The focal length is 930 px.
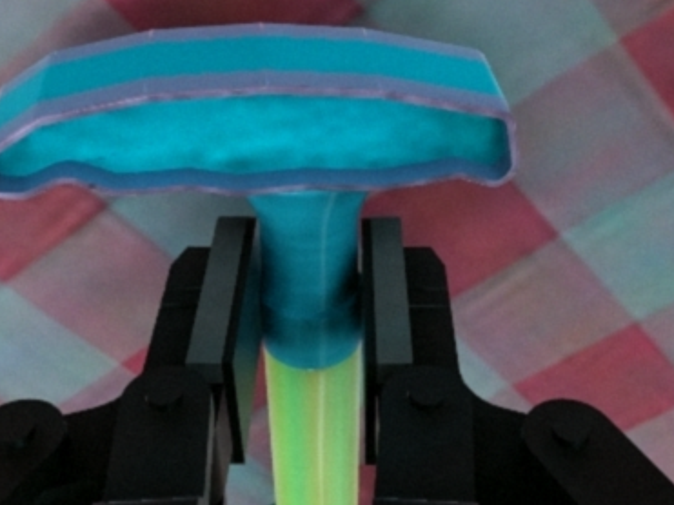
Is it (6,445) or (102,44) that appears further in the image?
(102,44)

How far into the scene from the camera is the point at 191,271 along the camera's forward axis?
15.2 centimetres

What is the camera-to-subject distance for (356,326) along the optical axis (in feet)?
0.53

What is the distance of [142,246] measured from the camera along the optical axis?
0.618ft

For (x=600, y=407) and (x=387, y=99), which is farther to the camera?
(x=600, y=407)

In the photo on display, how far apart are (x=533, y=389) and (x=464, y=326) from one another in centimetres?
2.7

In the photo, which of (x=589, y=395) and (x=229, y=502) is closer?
(x=589, y=395)

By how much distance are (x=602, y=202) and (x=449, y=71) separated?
0.190 feet

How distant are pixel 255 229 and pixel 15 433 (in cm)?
5.2

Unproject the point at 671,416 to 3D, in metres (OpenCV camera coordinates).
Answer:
(0.079, 0.039, 0.221)

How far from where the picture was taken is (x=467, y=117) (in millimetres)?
137

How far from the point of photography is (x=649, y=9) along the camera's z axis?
0.15 metres

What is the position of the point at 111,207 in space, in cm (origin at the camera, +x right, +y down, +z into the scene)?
(-4.4, -0.9, 18.2)

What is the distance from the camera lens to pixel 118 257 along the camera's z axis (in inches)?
7.49

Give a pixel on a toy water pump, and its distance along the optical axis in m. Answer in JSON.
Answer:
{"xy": [160, 118], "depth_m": 0.132}

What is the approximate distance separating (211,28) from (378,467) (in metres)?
0.07

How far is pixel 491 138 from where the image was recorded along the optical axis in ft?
0.46

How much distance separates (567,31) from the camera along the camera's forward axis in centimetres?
15.8
